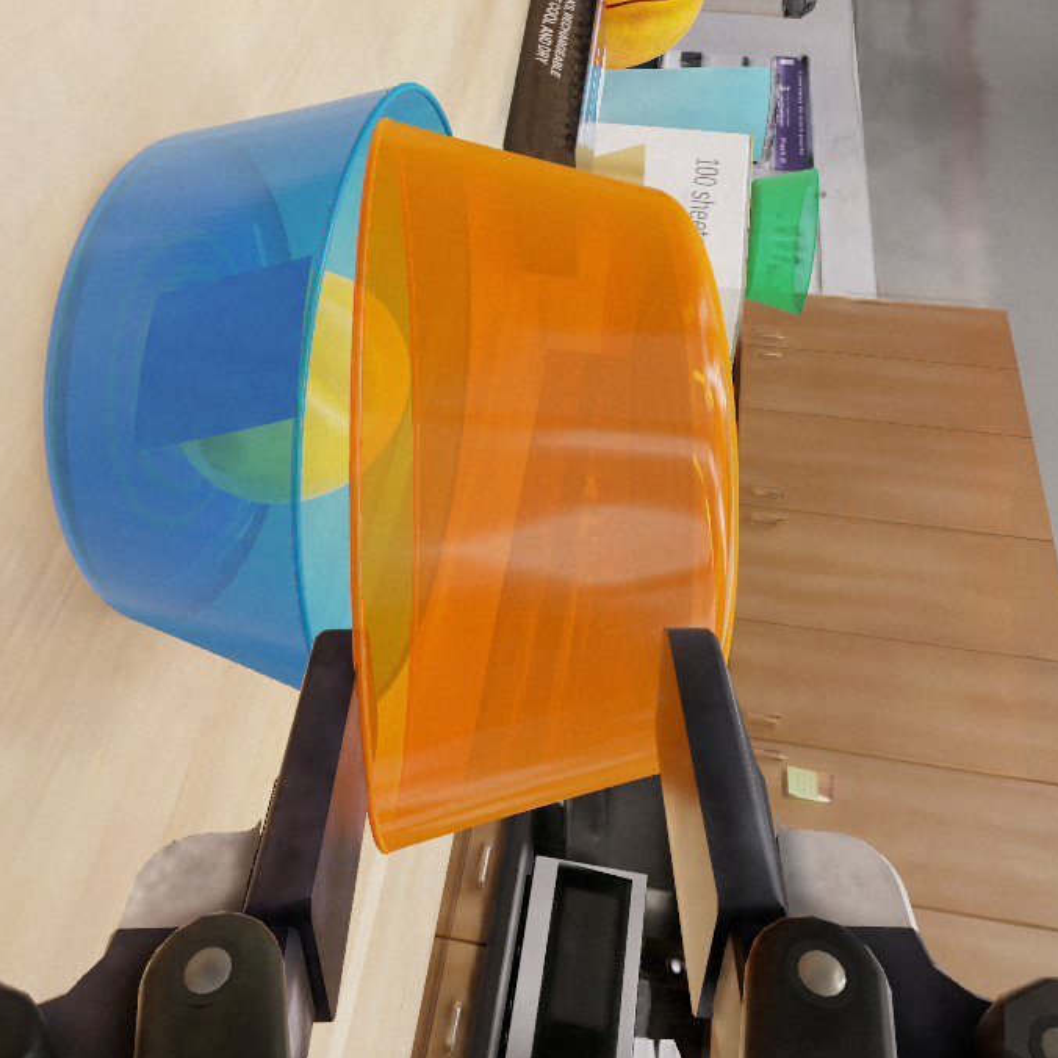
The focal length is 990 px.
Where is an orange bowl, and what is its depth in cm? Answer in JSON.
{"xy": [521, 628], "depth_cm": 12.0}
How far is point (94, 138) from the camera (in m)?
0.168
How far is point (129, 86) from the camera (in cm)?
17.7
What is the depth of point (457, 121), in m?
0.437
